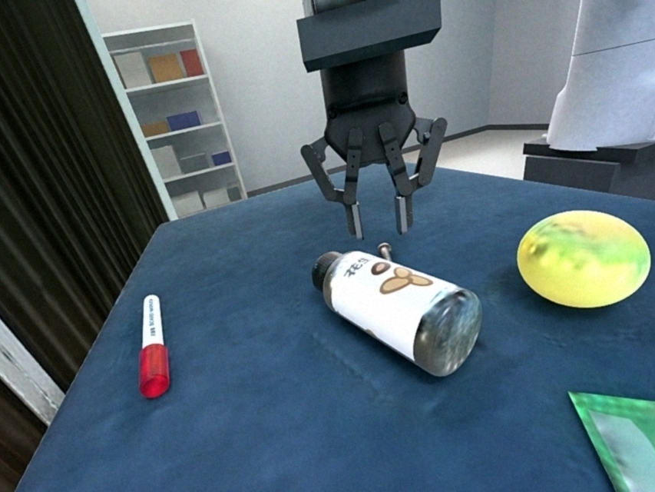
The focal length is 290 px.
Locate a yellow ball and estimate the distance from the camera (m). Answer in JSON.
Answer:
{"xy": [618, 256], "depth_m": 0.186}

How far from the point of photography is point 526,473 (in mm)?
139

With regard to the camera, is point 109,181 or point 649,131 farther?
point 109,181

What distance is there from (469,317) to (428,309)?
2.8 cm

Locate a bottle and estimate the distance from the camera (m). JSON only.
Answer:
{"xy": [411, 328], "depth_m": 0.172}

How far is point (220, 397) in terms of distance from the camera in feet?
0.64

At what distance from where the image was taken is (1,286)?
416mm

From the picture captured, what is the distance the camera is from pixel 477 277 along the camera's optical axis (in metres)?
0.27

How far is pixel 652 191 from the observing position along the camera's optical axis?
1.728ft

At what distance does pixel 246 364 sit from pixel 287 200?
1.411ft

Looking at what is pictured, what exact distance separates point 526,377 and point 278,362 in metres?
0.16

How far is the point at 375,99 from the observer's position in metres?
0.25

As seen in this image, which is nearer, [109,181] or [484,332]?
[484,332]

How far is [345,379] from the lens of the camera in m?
0.20

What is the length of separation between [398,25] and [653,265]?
10.74 inches

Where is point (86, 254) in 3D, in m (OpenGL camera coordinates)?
(-0.529, -0.018, -0.587)

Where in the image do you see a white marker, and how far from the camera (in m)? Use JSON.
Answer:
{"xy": [150, 327], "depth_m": 0.251}

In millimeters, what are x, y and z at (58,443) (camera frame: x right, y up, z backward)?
(-183, -134, -180)

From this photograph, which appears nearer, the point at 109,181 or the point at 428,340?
the point at 428,340

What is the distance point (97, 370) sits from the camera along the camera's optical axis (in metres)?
0.24
